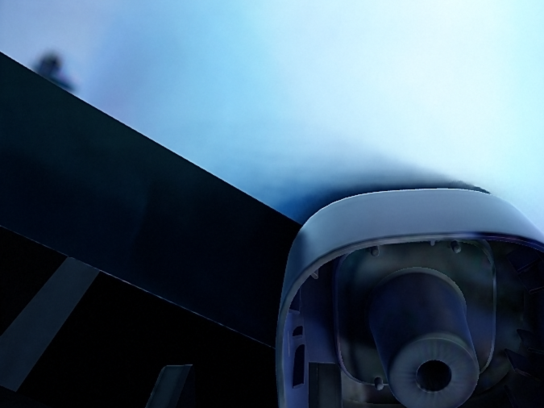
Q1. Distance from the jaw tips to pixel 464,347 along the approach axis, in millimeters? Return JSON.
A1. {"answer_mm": 20}

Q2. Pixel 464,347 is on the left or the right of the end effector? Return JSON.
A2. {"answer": "right"}

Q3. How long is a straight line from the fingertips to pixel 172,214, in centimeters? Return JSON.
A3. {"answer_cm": 7.3}

